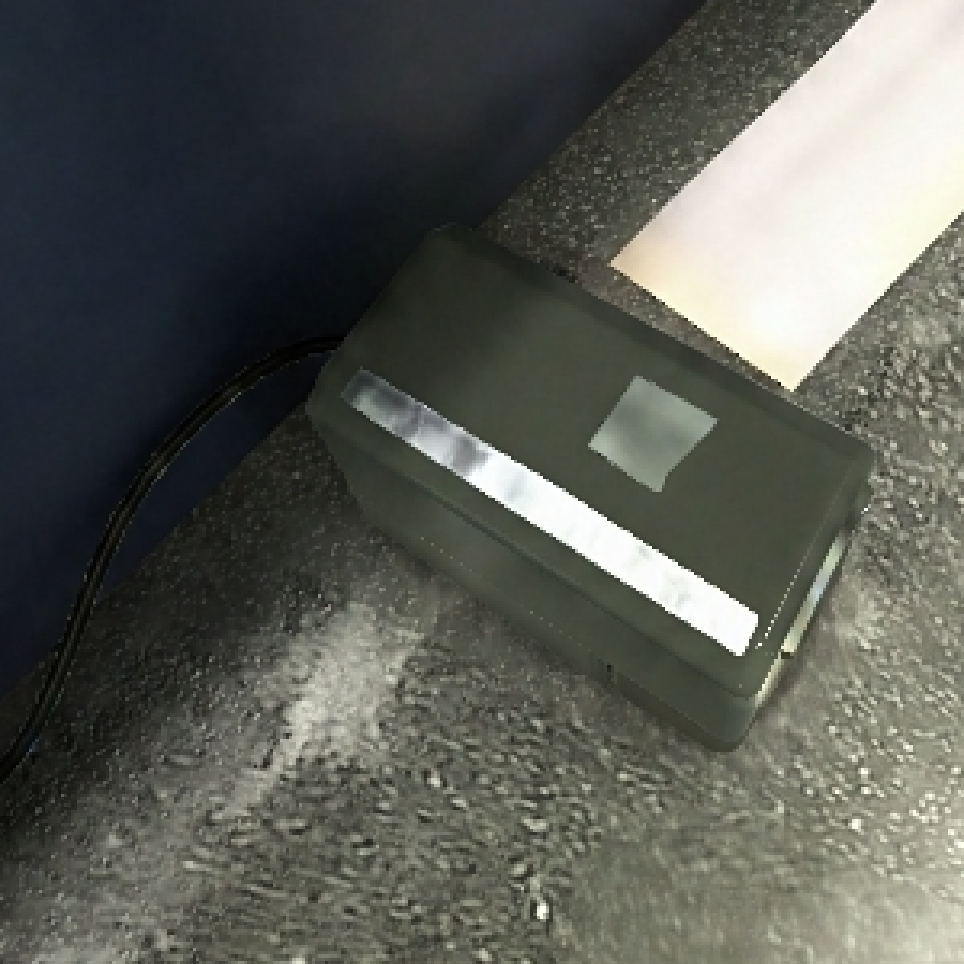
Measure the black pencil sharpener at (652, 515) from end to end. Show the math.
True size ~ 15.3 cm
Endpoints: (347, 334), (819, 614)
Apparent size = sqrt((819 - 347)**2 + (614 - 334)**2) = 549 px
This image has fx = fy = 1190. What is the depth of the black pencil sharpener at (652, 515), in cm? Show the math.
Depth = focal length * true size / apparent size = 1190 * 15.3 / 549 = 33.2 cm
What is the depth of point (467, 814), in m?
0.379
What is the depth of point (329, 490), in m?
0.432
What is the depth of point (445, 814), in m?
0.379
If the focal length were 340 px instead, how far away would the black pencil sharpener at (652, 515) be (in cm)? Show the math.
Depth = focal length * true size / apparent size = 340 * 15.3 / 549 = 9.5 cm
